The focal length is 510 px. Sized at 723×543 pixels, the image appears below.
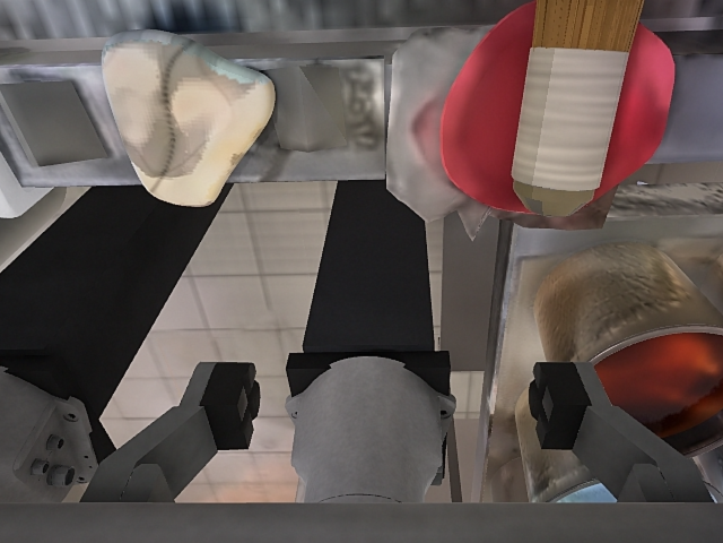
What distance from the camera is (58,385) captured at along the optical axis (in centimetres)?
56.3

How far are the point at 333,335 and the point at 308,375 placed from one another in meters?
0.049

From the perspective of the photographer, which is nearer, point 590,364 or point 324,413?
point 590,364

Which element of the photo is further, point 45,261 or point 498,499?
point 45,261

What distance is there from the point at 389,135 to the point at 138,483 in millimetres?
250

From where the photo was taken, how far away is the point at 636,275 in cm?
39.6

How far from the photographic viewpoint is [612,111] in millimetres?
257

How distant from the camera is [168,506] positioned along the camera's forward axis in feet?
0.317

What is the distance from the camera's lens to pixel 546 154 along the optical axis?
0.264 meters

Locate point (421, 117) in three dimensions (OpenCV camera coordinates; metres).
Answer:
(0.037, -0.094, 0.308)

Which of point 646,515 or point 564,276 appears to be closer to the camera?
point 646,515

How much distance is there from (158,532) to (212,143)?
0.250 meters

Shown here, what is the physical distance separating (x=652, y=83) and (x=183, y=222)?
0.794m

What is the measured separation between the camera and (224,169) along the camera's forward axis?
1.051ft

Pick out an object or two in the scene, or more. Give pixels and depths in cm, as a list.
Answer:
- bamboo wok brush (565, 180): 26.5 cm
- cream folded cloth (179, 93): 28.7 cm

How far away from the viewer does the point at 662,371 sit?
1.262 feet

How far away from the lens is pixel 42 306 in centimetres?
62.6

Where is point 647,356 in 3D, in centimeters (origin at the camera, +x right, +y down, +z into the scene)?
(22.0, 6.5, 37.7)
